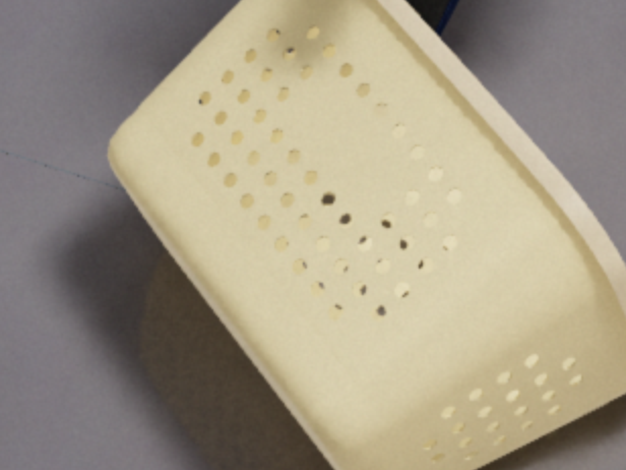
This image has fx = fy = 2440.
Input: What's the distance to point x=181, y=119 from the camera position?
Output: 946 millimetres
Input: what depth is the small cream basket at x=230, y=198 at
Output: 921 millimetres
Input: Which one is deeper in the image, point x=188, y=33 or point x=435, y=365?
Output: point x=188, y=33
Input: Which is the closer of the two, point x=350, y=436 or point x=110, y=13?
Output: point x=350, y=436
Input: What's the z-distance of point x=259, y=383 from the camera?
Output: 978 millimetres
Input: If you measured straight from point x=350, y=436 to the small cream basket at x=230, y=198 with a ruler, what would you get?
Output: 108 millimetres
